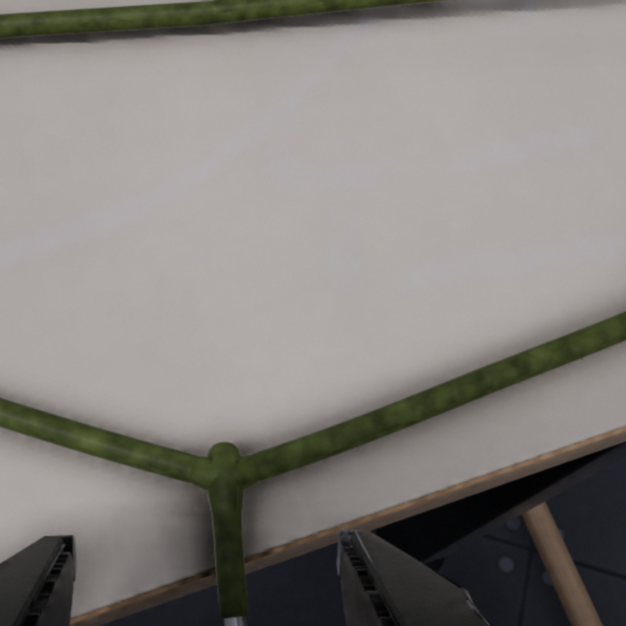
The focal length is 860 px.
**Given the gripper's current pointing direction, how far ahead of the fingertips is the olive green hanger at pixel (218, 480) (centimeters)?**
2 centimeters.

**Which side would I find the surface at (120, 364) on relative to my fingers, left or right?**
Left.

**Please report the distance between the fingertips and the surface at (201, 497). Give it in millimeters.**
25 millimeters.

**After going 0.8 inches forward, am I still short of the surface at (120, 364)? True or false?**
True.

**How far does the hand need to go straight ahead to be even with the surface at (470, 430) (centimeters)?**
3 centimeters.

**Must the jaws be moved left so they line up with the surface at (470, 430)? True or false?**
False.

